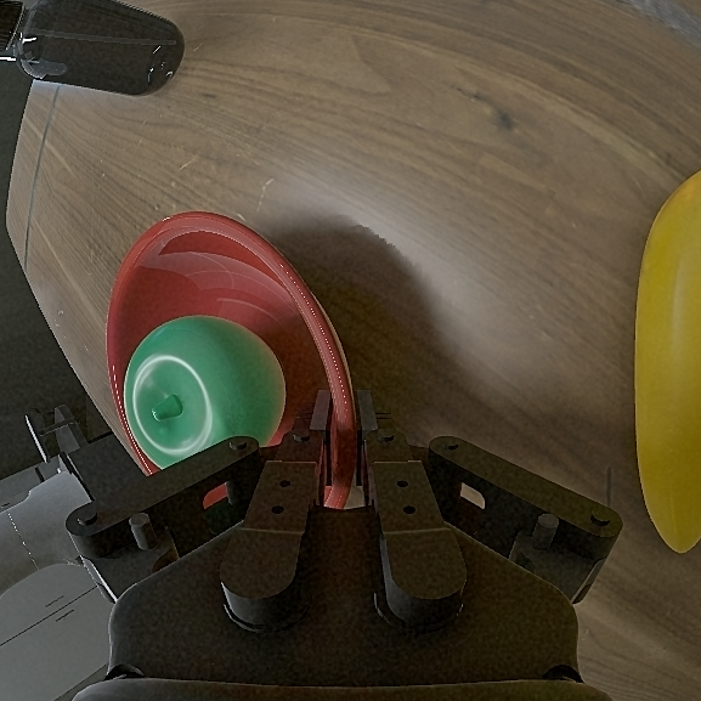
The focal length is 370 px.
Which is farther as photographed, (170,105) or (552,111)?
(170,105)

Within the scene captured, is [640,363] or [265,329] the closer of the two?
[640,363]

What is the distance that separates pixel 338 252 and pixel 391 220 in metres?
0.029

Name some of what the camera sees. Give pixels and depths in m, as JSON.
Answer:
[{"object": "yellow banana", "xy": [689, 220], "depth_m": 0.071}, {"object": "spray bottle", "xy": [145, 61], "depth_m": 0.153}]

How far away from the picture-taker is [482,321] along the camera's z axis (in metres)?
0.140

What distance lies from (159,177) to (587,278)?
25.5 centimetres

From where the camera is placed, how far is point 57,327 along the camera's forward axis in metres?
0.358

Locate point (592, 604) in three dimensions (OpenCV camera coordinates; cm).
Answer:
(13.4, 14.1, 13.8)

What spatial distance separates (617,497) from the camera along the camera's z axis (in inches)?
4.94

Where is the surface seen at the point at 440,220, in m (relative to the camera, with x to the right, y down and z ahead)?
(0.036, -0.052, 0.138)

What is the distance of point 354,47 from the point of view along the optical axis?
0.433ft

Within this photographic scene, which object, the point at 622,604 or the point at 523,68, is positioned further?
the point at 622,604

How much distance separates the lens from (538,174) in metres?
0.116

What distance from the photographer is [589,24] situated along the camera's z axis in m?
0.084

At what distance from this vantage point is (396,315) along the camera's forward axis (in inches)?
6.17

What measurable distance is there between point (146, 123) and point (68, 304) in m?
0.234

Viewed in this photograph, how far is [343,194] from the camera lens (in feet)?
0.506

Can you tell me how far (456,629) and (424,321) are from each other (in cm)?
12.2
